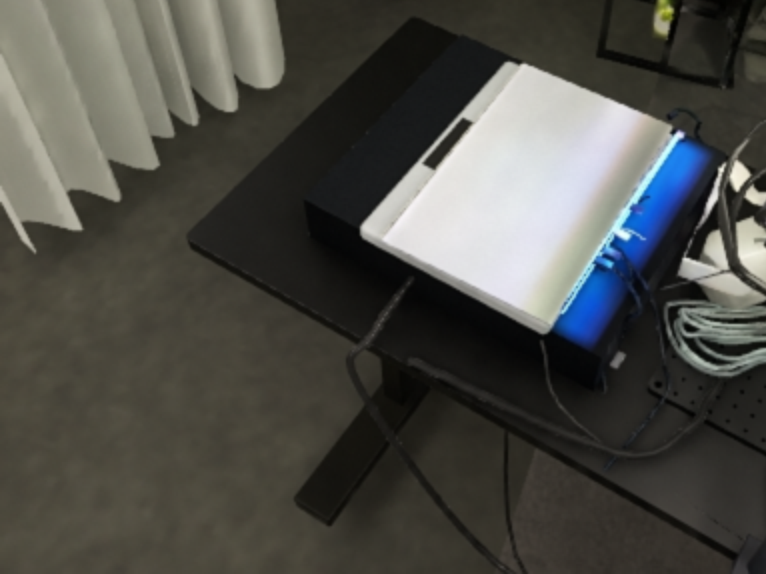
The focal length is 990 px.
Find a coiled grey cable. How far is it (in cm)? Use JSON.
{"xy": [725, 333], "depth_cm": 136.0}
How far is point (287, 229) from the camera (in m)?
1.485
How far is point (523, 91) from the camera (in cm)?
149.8
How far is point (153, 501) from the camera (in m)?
2.032
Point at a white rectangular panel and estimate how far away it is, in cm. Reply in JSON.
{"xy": [513, 241], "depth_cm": 131.9}
